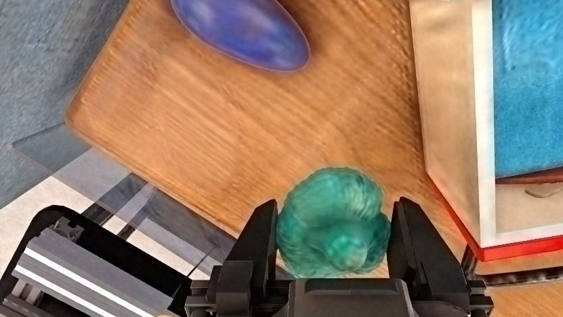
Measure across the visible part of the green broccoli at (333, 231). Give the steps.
Actual size ≈ 4.8 cm
Edges: (333, 167), (333, 276)
Size in pixels = 276 − 167 = 109 px
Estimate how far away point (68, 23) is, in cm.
19.9
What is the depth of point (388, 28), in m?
0.204
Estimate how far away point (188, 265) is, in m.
1.112
